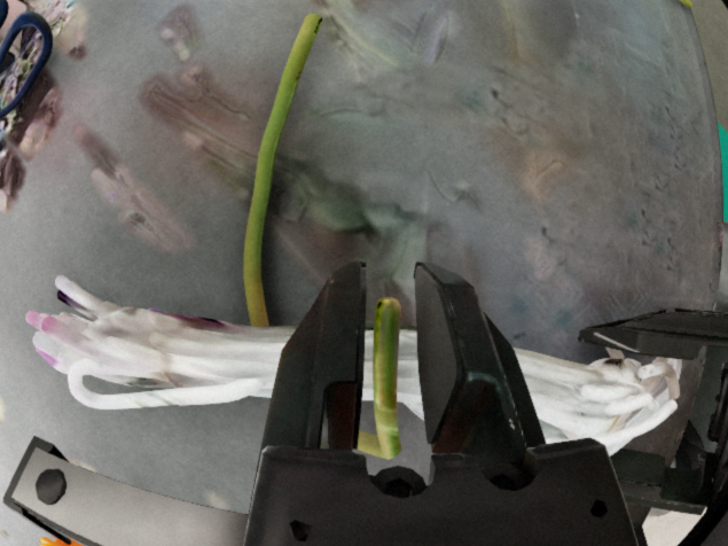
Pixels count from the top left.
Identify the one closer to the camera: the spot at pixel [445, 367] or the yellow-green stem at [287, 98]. The spot at pixel [445, 367].
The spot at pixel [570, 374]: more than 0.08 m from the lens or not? Yes.
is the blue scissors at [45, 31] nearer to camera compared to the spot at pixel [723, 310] Yes.
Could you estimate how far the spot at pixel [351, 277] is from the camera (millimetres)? 86 mm.
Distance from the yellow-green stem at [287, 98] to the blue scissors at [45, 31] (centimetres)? 17.1 cm.
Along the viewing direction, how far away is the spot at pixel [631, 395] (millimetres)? 112 mm.
